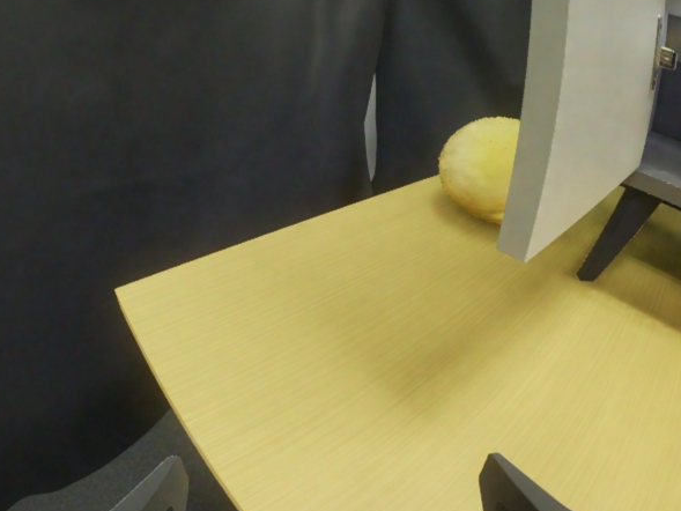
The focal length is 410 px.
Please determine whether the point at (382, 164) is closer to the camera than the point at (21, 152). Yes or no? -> No
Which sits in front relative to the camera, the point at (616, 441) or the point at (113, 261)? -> The point at (616, 441)
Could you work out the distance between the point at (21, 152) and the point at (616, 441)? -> 82.0 cm
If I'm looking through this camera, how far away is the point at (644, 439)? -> 21.2 cm
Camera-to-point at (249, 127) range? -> 76.9 cm
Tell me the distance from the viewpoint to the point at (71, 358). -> 70.3 cm
